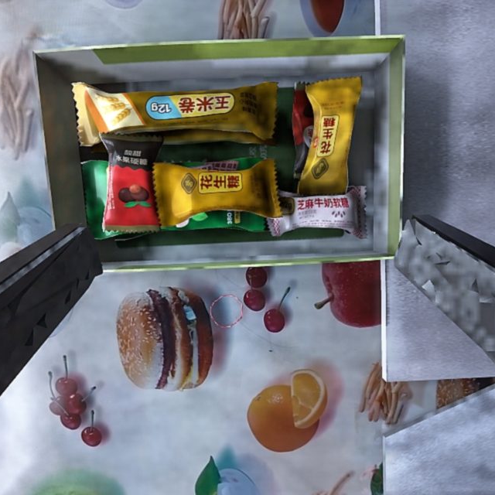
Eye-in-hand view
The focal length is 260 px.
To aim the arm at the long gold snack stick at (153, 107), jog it 58 mm left and 36 mm up.
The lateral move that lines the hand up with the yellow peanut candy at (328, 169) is 64 mm right.
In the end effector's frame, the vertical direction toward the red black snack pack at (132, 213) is down.
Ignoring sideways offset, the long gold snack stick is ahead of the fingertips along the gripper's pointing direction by 128 mm.
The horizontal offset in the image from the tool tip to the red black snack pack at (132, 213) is 76 mm left.
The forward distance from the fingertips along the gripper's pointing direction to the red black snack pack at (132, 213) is 104 mm.
